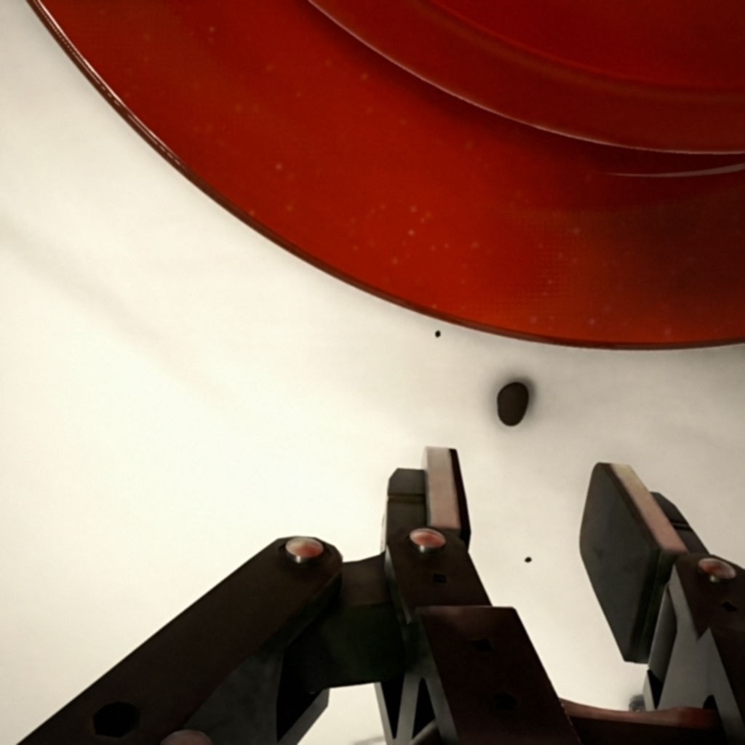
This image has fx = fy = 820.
(1) Before grasping the point at <74, 372>, should you move the gripper right?
Solution: no
(2) In this picture, the point at <397, 423> is left of the gripper or right?
Solution: left
(3) I need the approach-axis distance from the fingertips to the coffee bean. Use cm. No need to be exact.
Solution: 4
(4) Suppose you drive the end effector forward by 7 cm. Would you still come up short of the point at <397, 423>?
Solution: no
(5) sideways offset the point at <196, 458> vs gripper
Use cm. No need to be exact.
Solution: 8 to the left
(6) How far should the end effector advance along its axis to be level with the point at <196, 458> (cm)? No need to be exact.
Solution: 5
